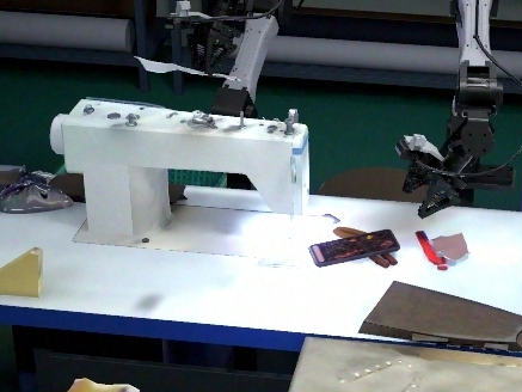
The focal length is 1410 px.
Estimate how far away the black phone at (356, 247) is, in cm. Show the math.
Physical span ~ 16.3 cm
Edges: (312, 257), (396, 239)
Span in pixels = sqrt((396 - 312)**2 + (257 - 239)**2) = 86 px
Depth = focal length * physical span / span in pixels = 1410 * 16.3 / 86 = 267.2 cm
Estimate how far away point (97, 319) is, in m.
2.456
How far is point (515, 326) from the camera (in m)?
2.395
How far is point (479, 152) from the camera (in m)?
2.501
